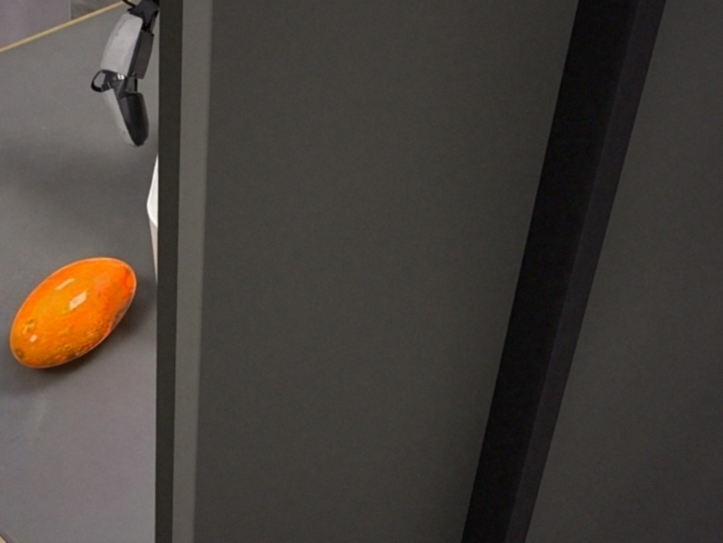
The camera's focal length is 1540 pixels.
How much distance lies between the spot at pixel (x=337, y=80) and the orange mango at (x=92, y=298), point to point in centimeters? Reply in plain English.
They're about 67.5 cm apart.
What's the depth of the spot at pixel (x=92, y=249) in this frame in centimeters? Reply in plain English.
125.0 cm, roughly.
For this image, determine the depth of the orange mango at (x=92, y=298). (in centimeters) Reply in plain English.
It's about 113.1 cm away.
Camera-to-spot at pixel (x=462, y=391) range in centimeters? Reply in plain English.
69.5 cm or so.
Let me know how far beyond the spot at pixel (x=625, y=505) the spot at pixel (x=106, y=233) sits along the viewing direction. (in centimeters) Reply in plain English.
27.5 cm, approximately.
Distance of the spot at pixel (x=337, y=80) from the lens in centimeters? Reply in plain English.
48.9 cm.
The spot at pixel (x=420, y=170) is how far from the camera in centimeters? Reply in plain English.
Its depth is about 56.0 cm.
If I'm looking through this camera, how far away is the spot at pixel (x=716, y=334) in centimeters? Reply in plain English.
That's 94.5 cm.
